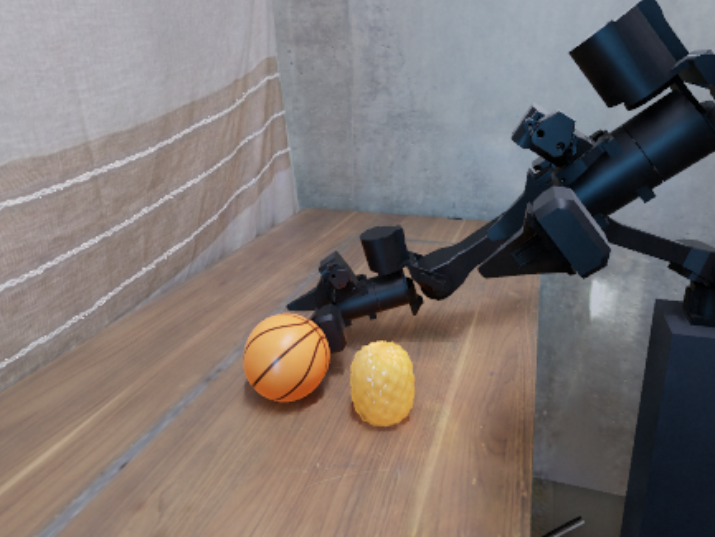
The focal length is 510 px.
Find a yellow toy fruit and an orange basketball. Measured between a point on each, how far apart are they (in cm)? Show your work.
Yellow toy fruit: pixel (380, 372), depth ≈ 63.0 cm
Orange basketball: pixel (278, 372), depth ≈ 64.9 cm
Difference across the image ≈ 13.1 cm
Depth difference = 64.9 - 63.0 = 1.9 cm
Straight-line distance = √(difference across the image² + depth difference²) = √(13.1² + 1.9²) = 13.2 cm
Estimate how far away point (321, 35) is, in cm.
150.9
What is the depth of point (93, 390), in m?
0.73
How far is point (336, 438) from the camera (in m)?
0.64
